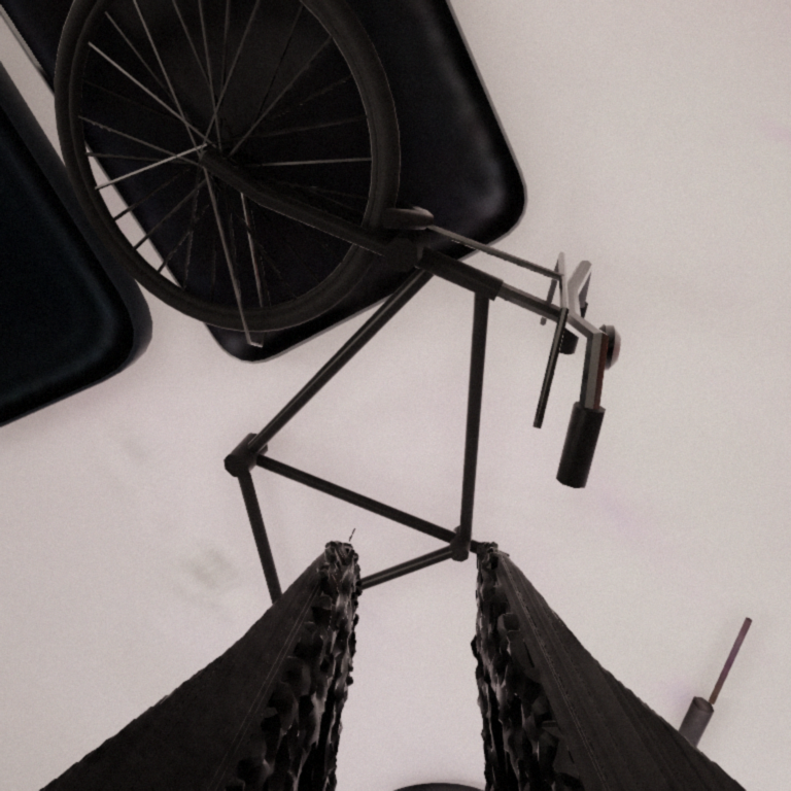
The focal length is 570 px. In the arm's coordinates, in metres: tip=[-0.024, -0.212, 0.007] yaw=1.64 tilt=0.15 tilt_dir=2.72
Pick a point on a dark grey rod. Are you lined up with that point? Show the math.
Dark grey rod: at (689, 726)
Spot straight below the gripper: (405, 452)
Gap right in the image ~ 0.087 m
Gap up in the image ~ -0.088 m
Image right, in the arm's axes = (cos(yaw), sin(yaw)) = (cos(1.64), sin(1.64)) = (-0.069, 0.998)
Image up, in the arm's axes = (-sin(yaw), cos(yaw)) = (-0.998, -0.069)
Move = gap right * image right + gap up * image up = 0.087 * (-0.069, 0.998) + (-0.088) * (-0.998, -0.069) = (0.082, 0.093) m
Target = tip + move = (-0.024, -0.212) + (0.082, 0.093) = (0.058, -0.119) m
Length of the move = sqrt(0.082**2 + 0.093**2) = 0.124 m
Lined up (within 0.02 m)? 0.124 >= 0.02, so no
